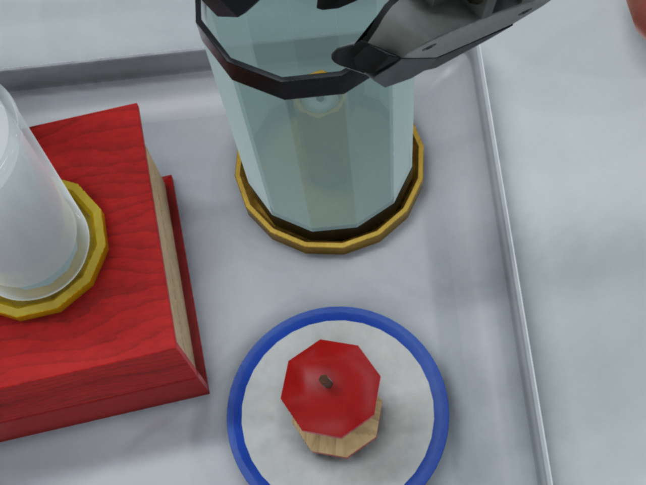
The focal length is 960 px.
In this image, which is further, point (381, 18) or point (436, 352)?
point (436, 352)

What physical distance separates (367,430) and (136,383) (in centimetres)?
10.2

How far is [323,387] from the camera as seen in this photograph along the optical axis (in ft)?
1.238

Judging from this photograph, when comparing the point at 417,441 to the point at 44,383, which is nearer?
the point at 44,383

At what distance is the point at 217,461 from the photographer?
43.4 cm

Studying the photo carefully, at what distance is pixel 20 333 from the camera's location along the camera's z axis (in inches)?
15.15

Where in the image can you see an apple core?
[319, 389]

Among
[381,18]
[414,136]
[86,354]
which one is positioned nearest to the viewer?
[381,18]

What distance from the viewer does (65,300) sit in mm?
384

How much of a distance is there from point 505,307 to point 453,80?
12.8 cm

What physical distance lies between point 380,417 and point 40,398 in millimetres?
148

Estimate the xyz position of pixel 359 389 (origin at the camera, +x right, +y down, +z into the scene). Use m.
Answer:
(0.014, 0.058, 0.377)

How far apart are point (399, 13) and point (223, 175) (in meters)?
0.240

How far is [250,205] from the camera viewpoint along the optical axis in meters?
0.472

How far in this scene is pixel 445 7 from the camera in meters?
0.264

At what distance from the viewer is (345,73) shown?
0.336m

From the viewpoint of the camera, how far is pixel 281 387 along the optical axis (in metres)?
0.435

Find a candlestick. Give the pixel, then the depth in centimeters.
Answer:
[248,199], 47.3 centimeters

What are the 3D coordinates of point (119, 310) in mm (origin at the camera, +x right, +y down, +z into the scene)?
(-82, 27, 385)
